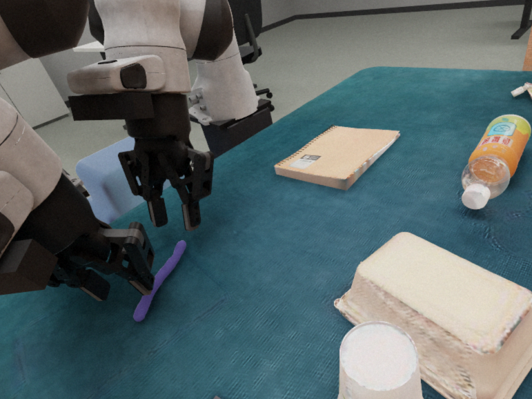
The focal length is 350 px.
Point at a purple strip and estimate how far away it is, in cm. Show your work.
Position in the image: (144, 302)
Edges: (135, 320), (168, 264)
Size in pixels = √((168 − 135)² + (320 − 264)²) = 65 px
True size ≈ 8.6 cm
Depth = focal length × true size / size in pixels = 350 × 8.6 / 65 = 46.3 cm
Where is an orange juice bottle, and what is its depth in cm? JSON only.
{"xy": [506, 132], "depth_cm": 49.9}
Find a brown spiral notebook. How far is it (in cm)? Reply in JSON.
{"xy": [339, 170], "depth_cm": 57.8}
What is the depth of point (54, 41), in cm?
26.5
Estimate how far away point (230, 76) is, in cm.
83.7
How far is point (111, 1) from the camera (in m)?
0.35
